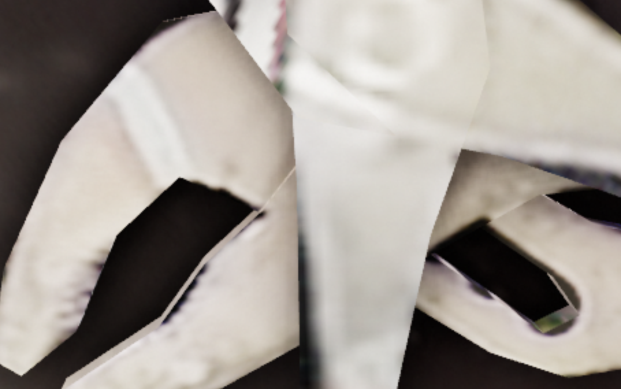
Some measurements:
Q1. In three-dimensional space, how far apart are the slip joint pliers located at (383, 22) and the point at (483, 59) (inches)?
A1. 0.5

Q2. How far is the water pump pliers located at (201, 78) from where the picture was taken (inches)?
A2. 5.7

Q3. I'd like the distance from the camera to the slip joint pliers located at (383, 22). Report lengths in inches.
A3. 5.3

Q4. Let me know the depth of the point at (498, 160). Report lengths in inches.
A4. 5.8

